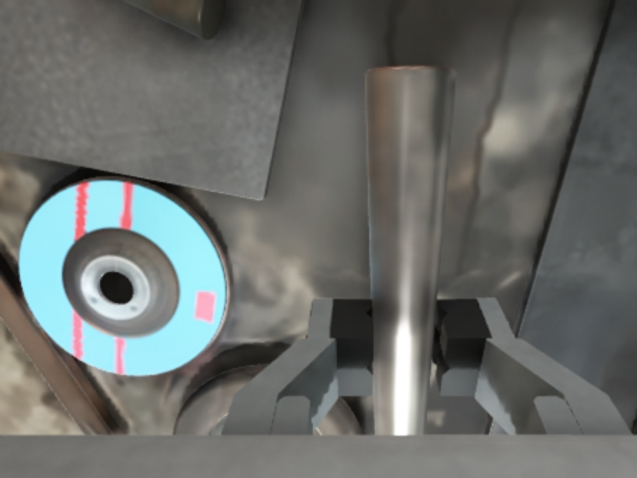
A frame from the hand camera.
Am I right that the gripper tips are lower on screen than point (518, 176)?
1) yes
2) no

1

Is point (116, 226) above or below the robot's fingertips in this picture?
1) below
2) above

2

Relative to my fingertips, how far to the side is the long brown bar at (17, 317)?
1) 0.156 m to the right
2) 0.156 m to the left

2

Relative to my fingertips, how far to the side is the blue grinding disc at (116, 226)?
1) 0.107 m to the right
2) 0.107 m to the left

2

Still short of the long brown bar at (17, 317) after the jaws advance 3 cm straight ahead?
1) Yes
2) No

1

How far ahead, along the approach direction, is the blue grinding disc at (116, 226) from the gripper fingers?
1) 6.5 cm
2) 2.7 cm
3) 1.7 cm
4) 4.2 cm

1

